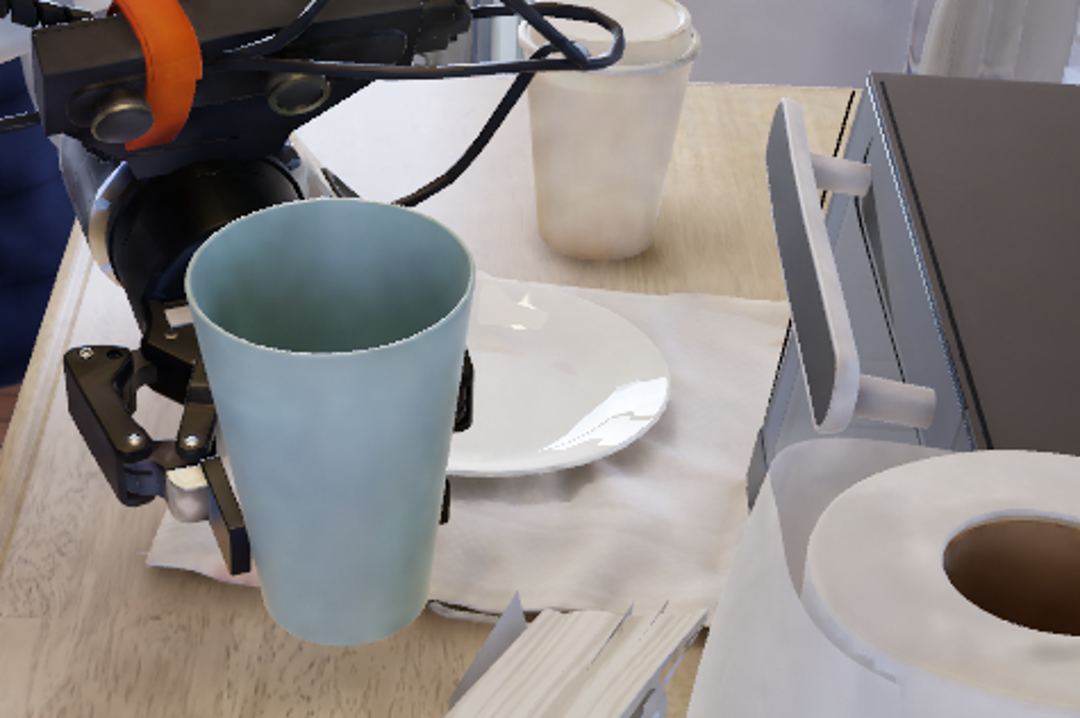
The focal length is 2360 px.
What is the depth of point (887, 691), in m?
0.420
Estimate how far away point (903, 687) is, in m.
0.418
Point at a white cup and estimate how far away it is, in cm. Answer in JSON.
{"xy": [617, 169], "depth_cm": 114.5}
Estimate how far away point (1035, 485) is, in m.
0.471
